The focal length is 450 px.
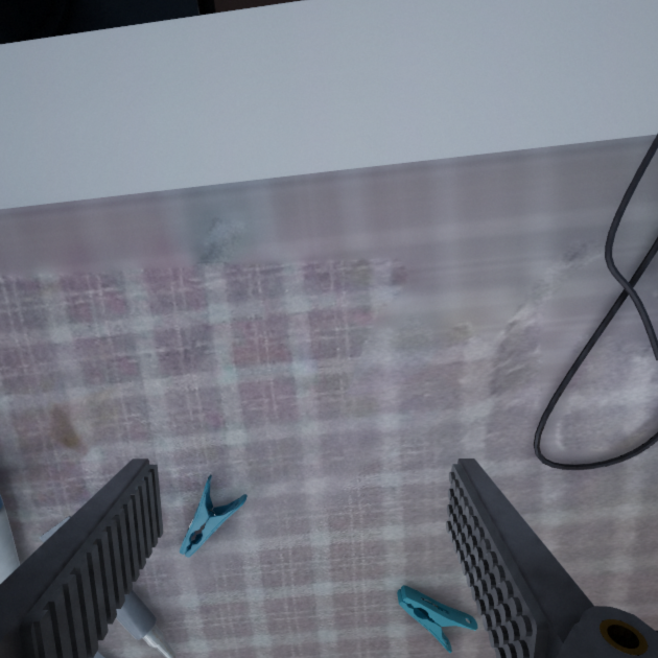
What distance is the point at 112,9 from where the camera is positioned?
2.118 ft

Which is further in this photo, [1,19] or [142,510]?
[1,19]

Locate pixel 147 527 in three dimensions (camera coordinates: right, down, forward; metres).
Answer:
(-0.048, 0.053, 0.120)

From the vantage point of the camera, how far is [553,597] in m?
0.078

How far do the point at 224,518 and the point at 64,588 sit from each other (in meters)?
0.211

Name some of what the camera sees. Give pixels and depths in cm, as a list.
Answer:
- blue clothes peg (217, 515): 28.2 cm
- black cable (570, 371): 26.0 cm

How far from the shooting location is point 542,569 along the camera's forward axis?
8.5cm

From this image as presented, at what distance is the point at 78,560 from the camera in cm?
8.9

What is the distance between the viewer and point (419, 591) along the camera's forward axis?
0.999 feet

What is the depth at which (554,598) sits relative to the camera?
0.257ft

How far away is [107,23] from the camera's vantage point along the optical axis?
2.132 feet

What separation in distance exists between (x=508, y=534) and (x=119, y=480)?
0.094 metres

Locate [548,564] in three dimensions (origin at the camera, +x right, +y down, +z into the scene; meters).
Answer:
(0.042, 0.045, 0.086)

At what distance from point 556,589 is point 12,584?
98 mm

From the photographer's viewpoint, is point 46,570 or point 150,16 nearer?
point 46,570

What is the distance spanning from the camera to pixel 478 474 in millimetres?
118

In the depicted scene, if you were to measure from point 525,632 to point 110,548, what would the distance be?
0.086m

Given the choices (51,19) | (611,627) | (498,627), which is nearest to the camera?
(611,627)
